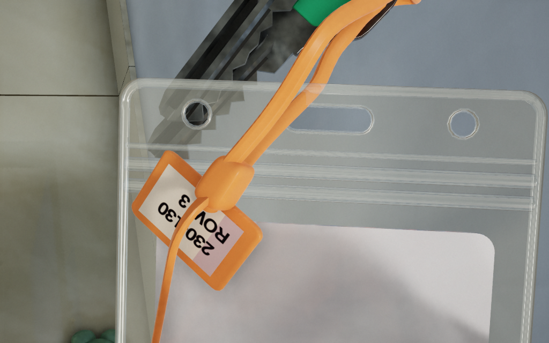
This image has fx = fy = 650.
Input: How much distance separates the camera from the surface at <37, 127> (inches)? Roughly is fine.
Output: 41
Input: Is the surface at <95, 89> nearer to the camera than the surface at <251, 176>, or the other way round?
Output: surface at <251, 176>
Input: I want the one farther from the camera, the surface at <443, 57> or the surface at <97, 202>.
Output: surface at <97, 202>
